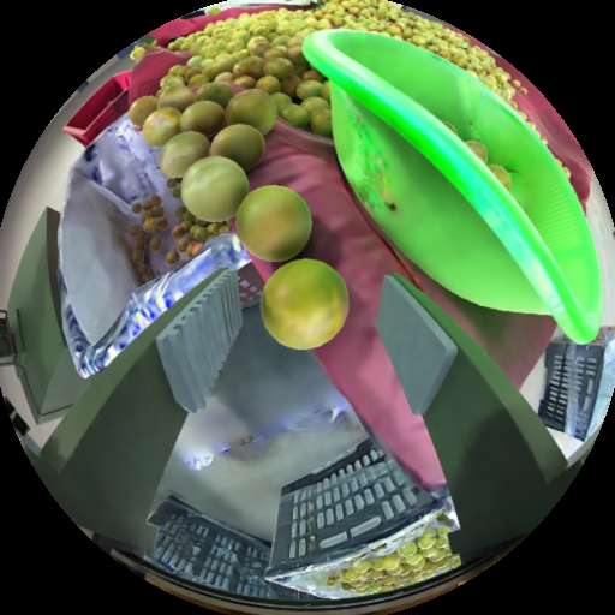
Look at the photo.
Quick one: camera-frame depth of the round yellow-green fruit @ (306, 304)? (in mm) 76 mm
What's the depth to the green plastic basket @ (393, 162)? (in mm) 63 mm
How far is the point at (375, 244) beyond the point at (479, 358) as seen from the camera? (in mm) 75 mm
